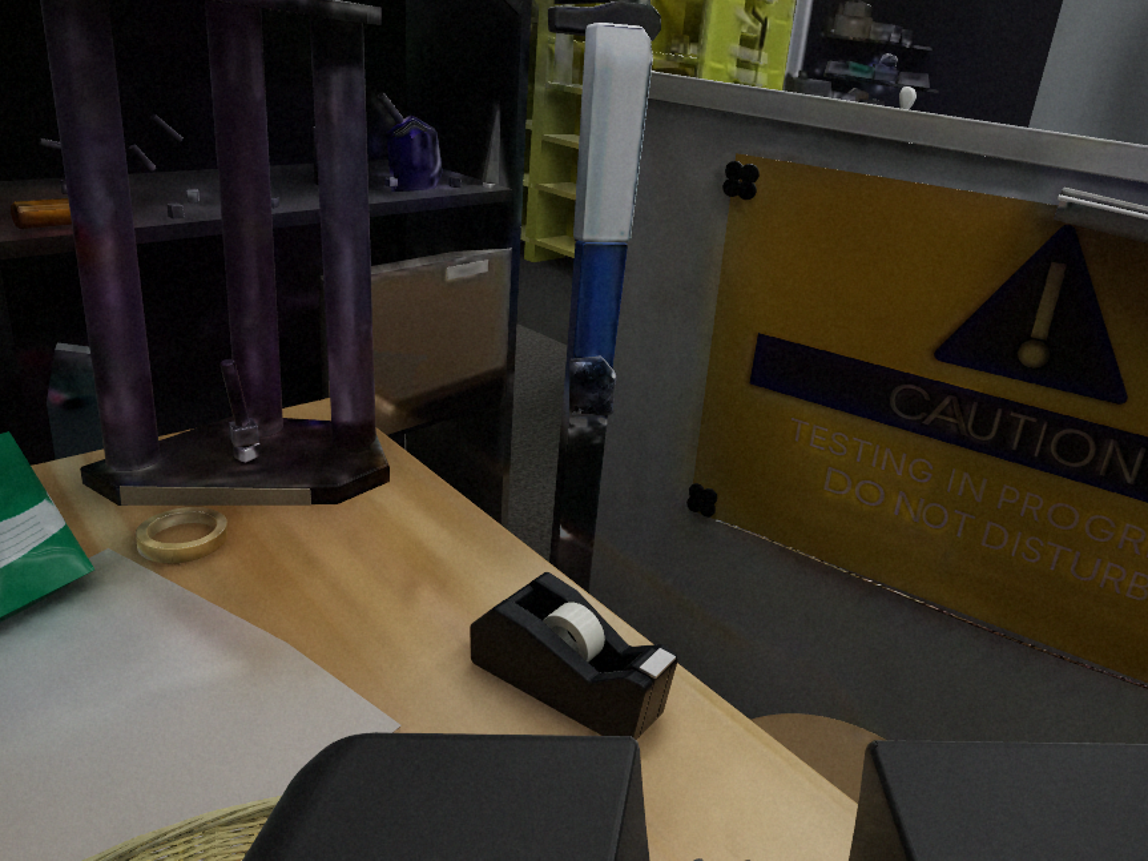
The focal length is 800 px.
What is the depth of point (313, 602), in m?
0.622
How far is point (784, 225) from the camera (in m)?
1.165
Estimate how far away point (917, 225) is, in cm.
107.4
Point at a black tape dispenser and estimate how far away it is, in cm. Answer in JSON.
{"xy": [589, 658], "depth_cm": 54.4}
